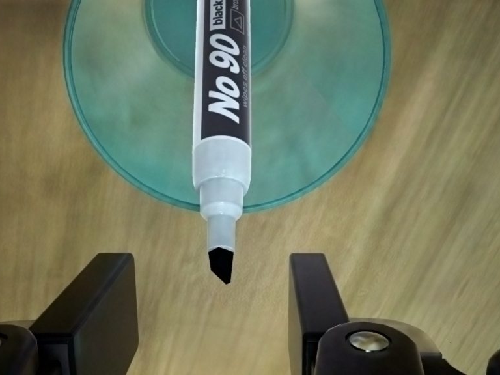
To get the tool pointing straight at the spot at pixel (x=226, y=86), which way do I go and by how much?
0.000m right / 0.043m up

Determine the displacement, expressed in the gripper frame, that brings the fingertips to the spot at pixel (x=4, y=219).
0.104m left / 0.016m down / 0.121m forward

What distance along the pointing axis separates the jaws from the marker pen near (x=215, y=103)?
0.041m

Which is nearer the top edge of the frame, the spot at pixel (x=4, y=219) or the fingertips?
the spot at pixel (x=4, y=219)

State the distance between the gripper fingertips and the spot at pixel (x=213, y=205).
0.027m

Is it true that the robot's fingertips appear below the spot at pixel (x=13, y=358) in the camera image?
no

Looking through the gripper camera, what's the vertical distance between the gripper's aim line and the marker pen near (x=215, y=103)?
0.038m up

